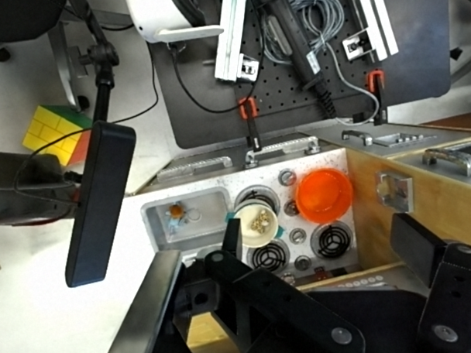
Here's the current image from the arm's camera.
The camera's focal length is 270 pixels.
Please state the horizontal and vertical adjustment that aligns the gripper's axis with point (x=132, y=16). Left: 201 millimetres, up: 173 millimetres.
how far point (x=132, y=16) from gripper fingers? 364 millimetres.
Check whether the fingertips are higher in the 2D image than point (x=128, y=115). No.
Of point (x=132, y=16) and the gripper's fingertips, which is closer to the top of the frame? Point (x=132, y=16).
